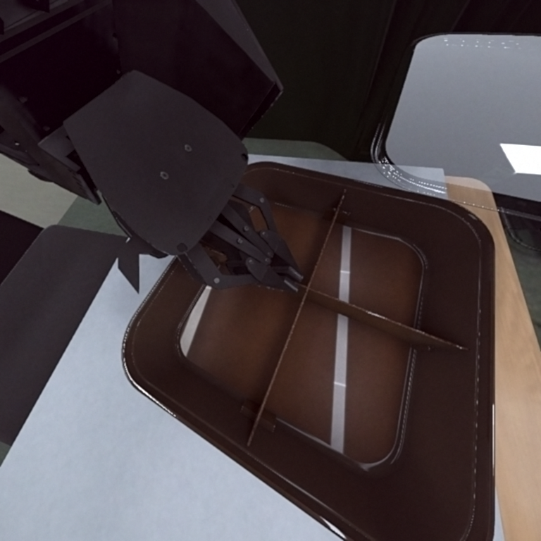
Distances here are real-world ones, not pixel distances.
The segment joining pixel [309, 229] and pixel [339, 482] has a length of 236 millimeters.
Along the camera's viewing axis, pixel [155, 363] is 148 millimeters out.
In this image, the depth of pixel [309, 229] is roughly 225 millimeters.
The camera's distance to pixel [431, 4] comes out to 536 millimeters.
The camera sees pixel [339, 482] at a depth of 115 millimeters.
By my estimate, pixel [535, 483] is 162 millimeters from the camera.
